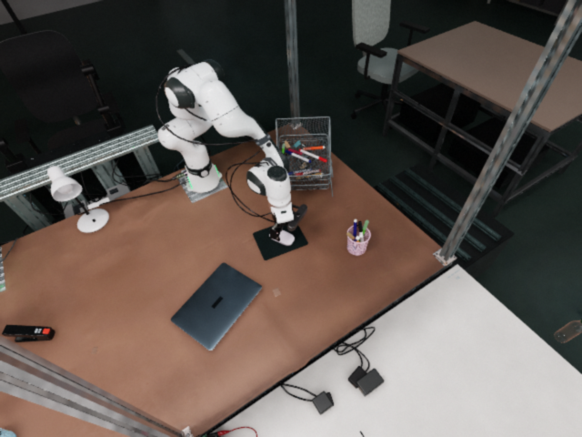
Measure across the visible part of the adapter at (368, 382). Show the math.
True span ≈ 8.3 cm
Endpoints: (360, 389), (380, 374)
Span in the image = √((380 − 360)² + (389 − 374)²) = 25 px
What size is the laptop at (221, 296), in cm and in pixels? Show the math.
True span ≈ 30.0 cm
Endpoints: (190, 335), (241, 273)
Span in the image = √((241 − 190)² + (335 − 273)²) = 80 px
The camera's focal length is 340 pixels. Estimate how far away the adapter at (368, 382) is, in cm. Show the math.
Distance = focal length × true span / span in the image = 340 × 8.3 / 25 = 112.9 cm
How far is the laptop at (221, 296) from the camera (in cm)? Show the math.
Distance = focal length × true span / span in the image = 340 × 30.0 / 80 = 127.5 cm
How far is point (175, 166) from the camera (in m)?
2.963
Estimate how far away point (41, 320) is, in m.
1.327
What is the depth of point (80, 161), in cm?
174.3
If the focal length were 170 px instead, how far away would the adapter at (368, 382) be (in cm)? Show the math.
Distance = focal length × true span / span in the image = 170 × 8.3 / 25 = 56.4 cm
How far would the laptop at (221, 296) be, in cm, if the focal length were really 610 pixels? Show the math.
Distance = focal length × true span / span in the image = 610 × 30.0 / 80 = 228.8 cm
